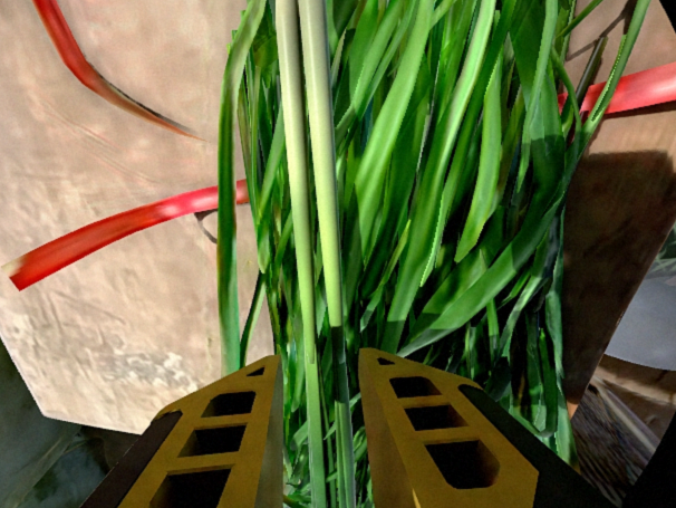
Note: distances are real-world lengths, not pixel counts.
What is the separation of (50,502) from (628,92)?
1437 mm

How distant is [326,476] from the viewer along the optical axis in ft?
0.515

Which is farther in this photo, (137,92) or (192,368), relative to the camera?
(192,368)

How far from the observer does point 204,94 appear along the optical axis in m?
0.134

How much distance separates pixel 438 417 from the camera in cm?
6.6

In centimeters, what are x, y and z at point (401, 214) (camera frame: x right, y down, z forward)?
(2.2, -1.4, 9.9)

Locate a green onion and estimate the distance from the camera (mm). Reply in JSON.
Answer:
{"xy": [329, 249], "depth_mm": 96}

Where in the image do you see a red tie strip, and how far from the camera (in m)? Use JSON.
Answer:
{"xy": [21, 275], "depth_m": 0.100}

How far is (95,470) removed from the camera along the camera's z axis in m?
0.991

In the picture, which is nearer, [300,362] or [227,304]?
[227,304]

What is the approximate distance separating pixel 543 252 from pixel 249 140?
127mm

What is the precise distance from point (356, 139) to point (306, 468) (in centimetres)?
24.4

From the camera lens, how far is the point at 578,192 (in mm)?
132

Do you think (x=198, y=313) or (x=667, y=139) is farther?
(x=198, y=313)

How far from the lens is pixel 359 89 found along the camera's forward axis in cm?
8.7

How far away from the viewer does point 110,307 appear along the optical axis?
0.196 meters

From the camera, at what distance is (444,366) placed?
0.156 metres

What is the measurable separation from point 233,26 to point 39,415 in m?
1.019

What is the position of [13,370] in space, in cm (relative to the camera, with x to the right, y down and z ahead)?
(-72.2, 25.8, 62.0)
